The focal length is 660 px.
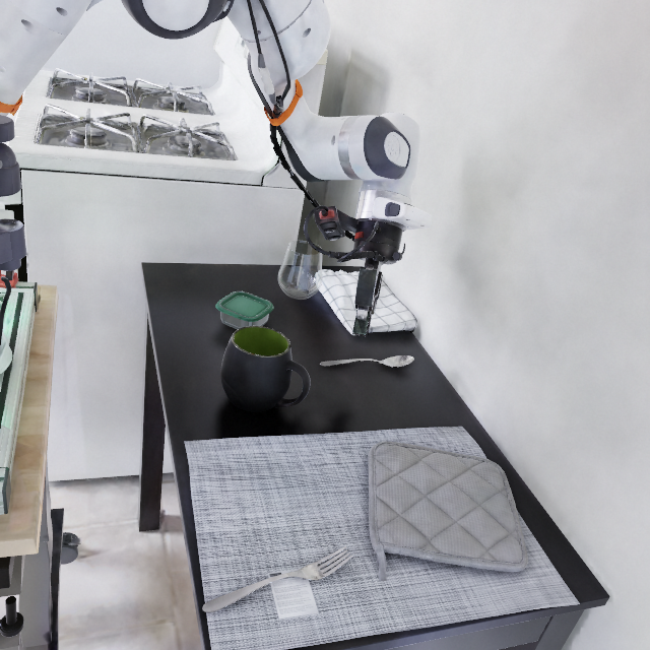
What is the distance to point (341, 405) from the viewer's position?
106.1cm

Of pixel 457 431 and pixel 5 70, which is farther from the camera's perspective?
pixel 457 431

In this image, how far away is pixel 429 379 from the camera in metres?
1.172

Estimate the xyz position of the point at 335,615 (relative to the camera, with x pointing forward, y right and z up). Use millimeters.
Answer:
(726, 12, -321)

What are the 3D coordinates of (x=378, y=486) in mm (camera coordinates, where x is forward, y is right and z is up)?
(897, 73, -221)

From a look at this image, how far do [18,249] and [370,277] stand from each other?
2.031 ft

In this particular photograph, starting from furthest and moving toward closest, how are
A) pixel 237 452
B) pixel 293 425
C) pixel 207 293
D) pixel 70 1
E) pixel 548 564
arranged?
pixel 207 293 → pixel 293 425 → pixel 237 452 → pixel 548 564 → pixel 70 1

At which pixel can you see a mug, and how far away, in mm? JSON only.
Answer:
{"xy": [262, 389], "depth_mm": 963}

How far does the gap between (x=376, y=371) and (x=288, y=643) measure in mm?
553

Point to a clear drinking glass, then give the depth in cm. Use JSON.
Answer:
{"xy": [308, 277], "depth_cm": 129.3}

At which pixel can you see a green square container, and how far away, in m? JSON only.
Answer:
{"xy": [242, 306], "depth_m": 1.208}

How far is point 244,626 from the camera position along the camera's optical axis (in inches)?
27.44

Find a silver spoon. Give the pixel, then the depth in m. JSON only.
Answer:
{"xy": [396, 360], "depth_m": 1.198}

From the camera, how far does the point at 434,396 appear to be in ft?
3.701

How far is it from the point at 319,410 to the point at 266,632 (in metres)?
0.396

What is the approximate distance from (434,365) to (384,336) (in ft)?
0.382

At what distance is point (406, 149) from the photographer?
39.69 inches

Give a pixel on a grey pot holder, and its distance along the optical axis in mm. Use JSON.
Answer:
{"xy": [402, 517], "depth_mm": 855}

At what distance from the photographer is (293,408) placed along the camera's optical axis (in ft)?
3.387

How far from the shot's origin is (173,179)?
141.9 centimetres

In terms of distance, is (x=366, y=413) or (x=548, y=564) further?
(x=366, y=413)

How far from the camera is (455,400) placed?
3.703ft

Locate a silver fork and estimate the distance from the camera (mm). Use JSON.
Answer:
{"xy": [314, 569], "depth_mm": 773}
